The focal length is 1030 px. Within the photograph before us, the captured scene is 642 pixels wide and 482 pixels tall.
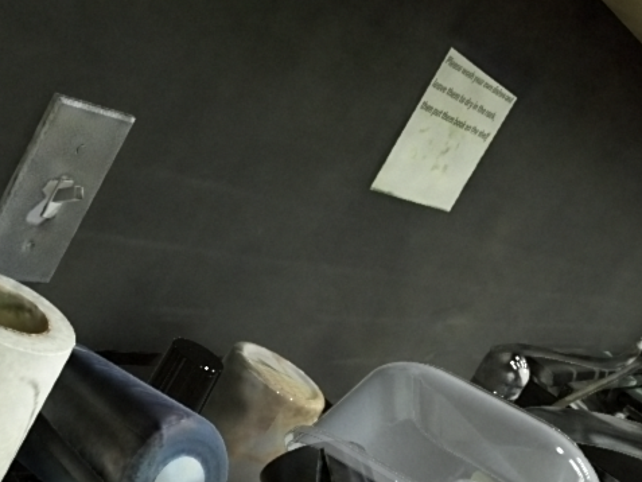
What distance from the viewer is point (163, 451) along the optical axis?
0.502 meters

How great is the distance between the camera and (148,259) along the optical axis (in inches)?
26.01

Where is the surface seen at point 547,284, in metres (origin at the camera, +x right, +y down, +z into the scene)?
(0.290, 0.054, 1.403)

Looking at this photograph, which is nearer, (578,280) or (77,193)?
(77,193)

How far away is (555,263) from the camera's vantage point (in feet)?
4.520

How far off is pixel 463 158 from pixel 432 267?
0.454 ft

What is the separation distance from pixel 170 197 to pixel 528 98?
0.481 m

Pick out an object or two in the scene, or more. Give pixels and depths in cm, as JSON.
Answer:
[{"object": "black dish rack", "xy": [84, 470], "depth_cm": 49.7}, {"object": "translucent plastic container", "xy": [469, 467], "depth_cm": 57.4}]

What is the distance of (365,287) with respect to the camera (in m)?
0.954

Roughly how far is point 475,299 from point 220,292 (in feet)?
1.705

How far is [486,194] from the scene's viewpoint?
1.062 m

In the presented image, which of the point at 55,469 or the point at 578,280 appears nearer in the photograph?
the point at 55,469

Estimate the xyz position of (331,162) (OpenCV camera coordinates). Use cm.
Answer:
(0.8, -5.9, 78.0)

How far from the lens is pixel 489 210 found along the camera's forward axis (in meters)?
1.092

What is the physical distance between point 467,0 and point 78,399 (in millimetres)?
453

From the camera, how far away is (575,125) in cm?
115.5

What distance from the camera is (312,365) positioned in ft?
3.144

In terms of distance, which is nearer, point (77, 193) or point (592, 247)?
point (77, 193)
